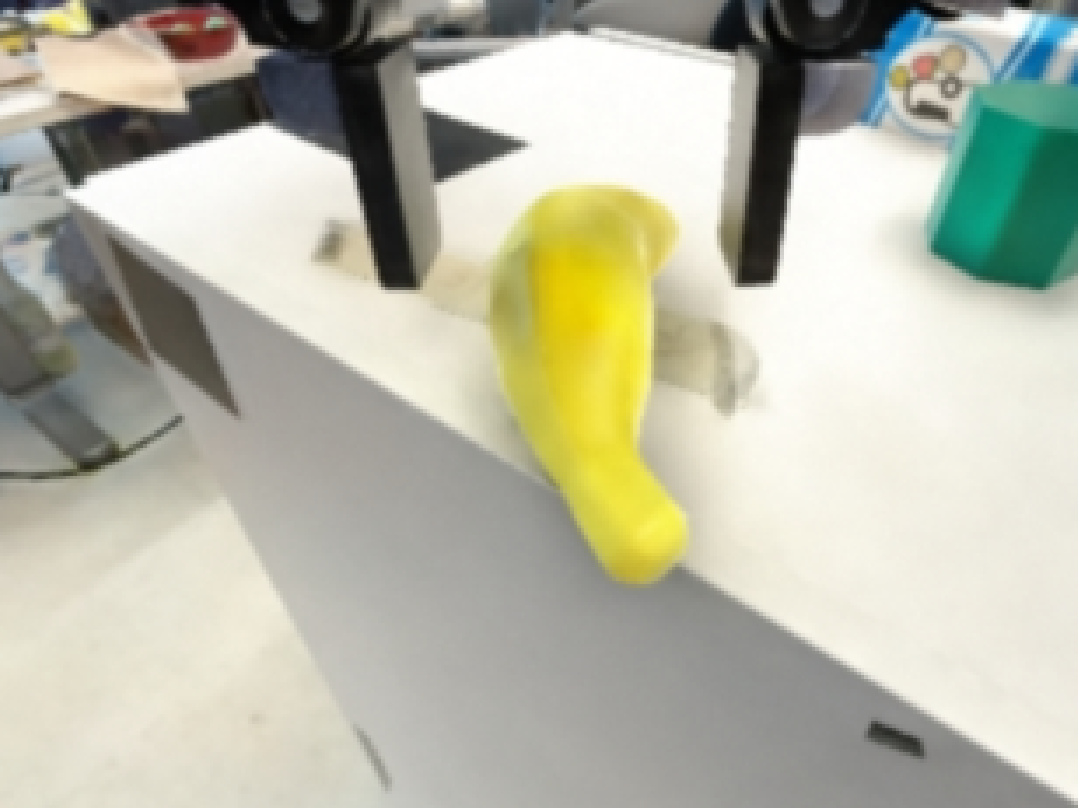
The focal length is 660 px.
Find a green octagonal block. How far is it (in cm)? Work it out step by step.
Location: (1034, 215)
Edges: (1003, 282), (1073, 84)
Span in pixels = sqrt((1073 - 1003)^2 + (282 - 84)^2) = 210 px
True span: about 5.3 cm
Distance from the camera = focal length * true span / span in pixels = 660 * 5.3 / 210 = 16.7 cm
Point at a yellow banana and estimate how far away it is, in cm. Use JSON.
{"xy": [593, 410], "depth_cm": 9.6}
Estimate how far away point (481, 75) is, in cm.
28.8
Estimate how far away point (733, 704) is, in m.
0.110
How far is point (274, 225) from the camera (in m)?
0.178
